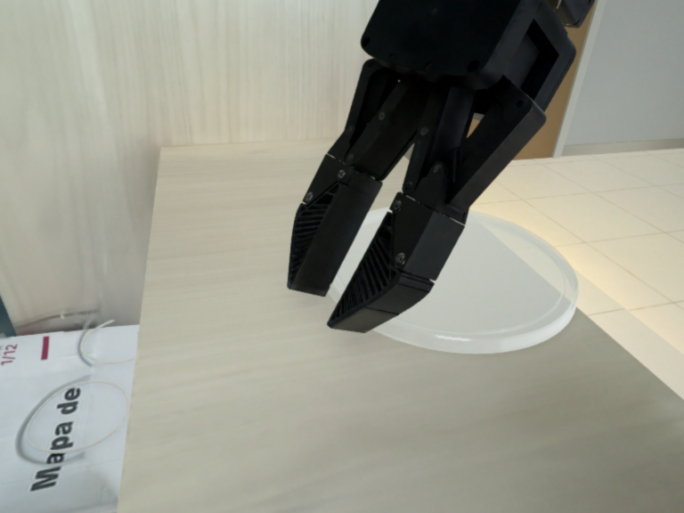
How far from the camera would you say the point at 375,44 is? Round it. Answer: around 22 cm
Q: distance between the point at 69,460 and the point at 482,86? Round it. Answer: around 45 cm
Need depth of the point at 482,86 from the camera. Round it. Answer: around 19 cm
